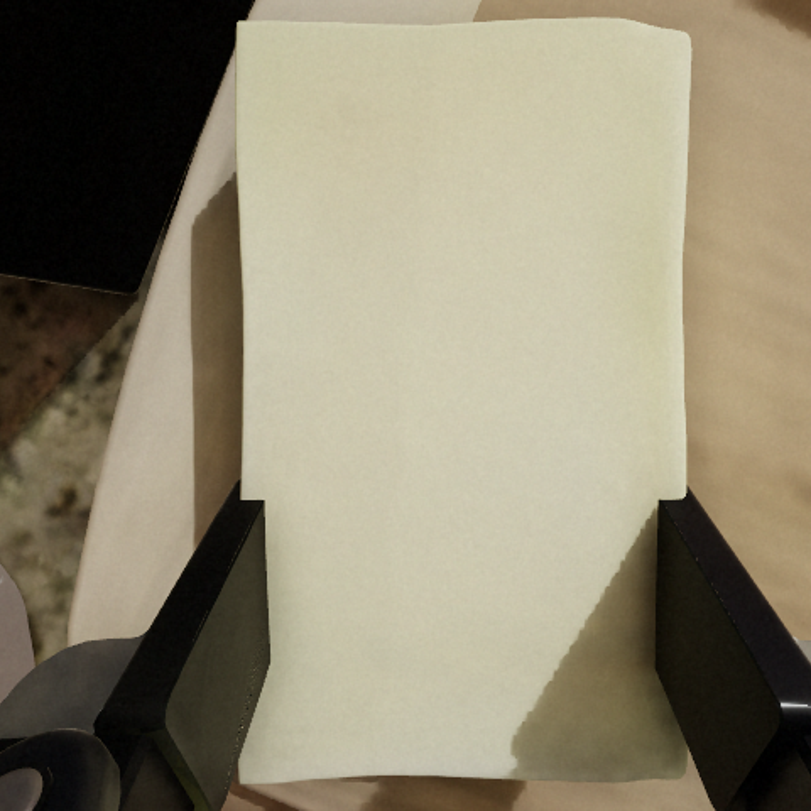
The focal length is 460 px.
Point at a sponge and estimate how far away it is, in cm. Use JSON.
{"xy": [411, 168], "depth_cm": 6.7}
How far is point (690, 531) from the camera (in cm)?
6.2
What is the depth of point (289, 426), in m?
0.07
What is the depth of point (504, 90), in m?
0.07
